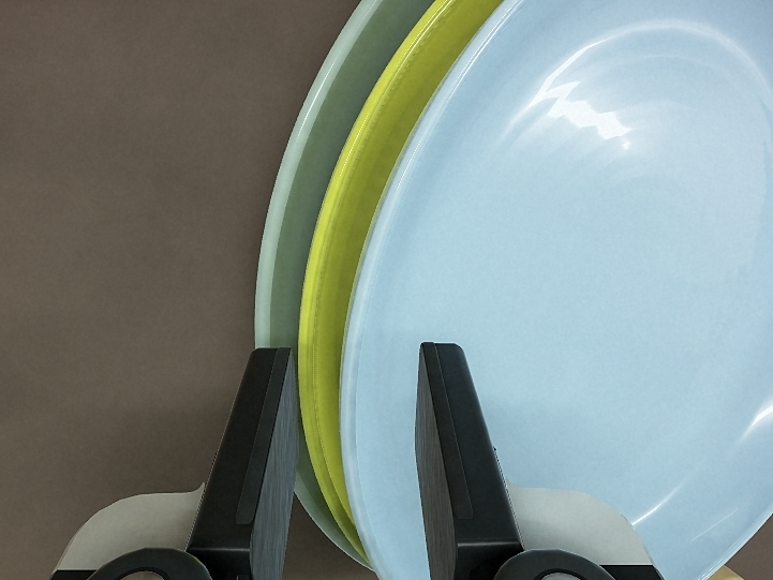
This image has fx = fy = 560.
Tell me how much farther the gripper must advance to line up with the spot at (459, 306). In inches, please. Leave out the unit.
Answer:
1.5
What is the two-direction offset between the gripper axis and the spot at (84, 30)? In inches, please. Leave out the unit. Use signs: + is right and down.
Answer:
[-2.0, -2.0]
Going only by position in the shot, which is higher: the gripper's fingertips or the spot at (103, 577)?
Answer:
the gripper's fingertips
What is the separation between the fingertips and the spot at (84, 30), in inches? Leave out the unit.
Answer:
3.3
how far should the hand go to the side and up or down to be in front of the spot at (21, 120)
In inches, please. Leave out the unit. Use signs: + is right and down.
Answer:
[-2.5, -1.4]
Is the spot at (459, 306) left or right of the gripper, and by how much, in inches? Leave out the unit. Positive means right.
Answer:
0.9
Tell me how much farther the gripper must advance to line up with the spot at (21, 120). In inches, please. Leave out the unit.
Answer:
1.4
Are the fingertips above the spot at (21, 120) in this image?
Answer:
no
